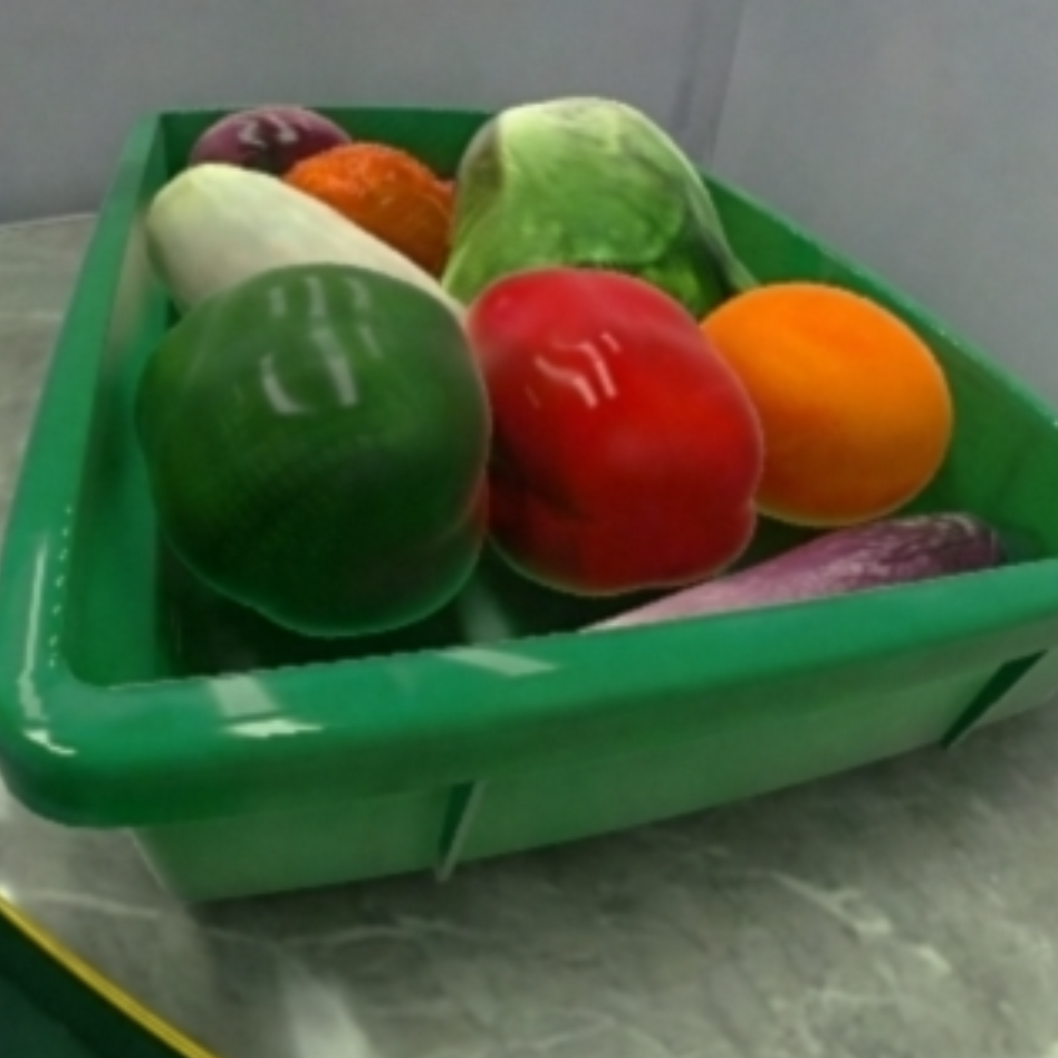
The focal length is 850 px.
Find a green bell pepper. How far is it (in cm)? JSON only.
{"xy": [262, 446], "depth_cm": 13.3}
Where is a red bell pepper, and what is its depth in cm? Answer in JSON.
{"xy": [584, 477], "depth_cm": 16.3}
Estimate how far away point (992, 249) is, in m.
0.33
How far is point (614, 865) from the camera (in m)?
0.15
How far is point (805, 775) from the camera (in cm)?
16.2
